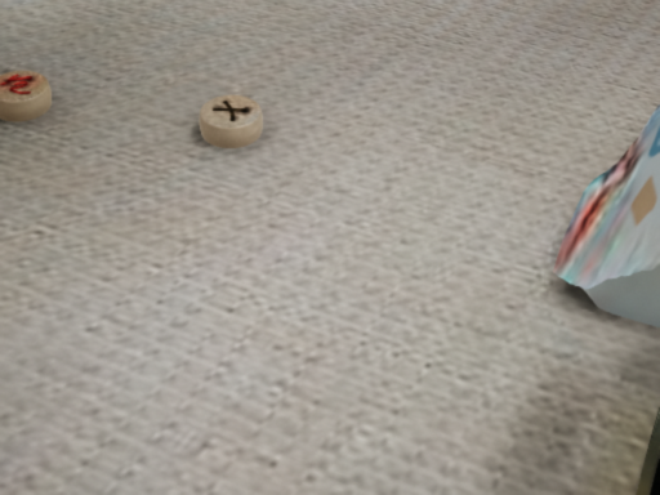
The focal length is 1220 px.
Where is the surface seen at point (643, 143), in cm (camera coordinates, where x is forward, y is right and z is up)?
(43.3, 11.1, 3.7)

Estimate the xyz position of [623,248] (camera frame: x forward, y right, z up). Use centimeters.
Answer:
(40.4, 9.7, 0.0)

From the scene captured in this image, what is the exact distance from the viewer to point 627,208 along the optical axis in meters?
0.416

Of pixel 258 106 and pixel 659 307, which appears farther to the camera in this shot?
pixel 258 106

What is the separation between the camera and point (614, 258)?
40.3 centimetres

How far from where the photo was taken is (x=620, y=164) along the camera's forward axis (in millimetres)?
433

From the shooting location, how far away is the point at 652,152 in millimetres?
425

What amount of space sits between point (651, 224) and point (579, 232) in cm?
2.7

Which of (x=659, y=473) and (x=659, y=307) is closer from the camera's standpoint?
(x=659, y=473)

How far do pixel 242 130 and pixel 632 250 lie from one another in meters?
0.161

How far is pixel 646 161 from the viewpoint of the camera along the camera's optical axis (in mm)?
424

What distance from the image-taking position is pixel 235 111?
0.484m

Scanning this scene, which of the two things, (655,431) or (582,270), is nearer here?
(655,431)

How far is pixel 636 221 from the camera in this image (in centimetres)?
40.8

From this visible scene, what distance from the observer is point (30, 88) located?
49.7 centimetres

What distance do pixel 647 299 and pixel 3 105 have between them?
10.36 inches

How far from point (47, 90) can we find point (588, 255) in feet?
0.754
